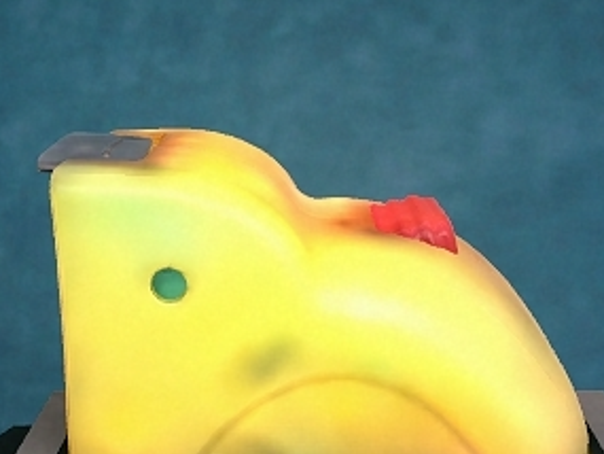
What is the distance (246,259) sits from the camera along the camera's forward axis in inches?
4.60

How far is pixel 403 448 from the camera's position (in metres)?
0.123

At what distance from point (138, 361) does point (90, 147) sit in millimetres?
29

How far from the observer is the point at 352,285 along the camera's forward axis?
12.0cm

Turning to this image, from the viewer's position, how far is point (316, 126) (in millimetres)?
333

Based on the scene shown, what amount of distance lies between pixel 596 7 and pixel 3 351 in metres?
0.221

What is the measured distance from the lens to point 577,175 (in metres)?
0.328

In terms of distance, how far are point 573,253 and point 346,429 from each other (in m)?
0.216

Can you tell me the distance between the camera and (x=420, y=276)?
121 mm

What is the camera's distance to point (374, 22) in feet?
1.112

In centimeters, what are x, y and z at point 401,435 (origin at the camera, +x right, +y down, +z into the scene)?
(1.2, 2.5, 12.3)

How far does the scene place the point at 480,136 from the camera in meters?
0.331

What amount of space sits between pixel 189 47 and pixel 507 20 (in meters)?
0.105

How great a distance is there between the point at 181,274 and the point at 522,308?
0.043 meters

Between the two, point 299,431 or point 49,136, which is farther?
point 49,136

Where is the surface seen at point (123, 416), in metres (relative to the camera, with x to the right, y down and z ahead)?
(-0.021, 0.022, 0.122)

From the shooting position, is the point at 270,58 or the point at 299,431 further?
the point at 270,58

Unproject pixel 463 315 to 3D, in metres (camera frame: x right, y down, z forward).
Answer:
(0.019, 0.010, 0.121)

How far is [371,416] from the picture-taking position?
0.123 metres

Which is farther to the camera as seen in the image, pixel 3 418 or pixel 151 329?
pixel 3 418
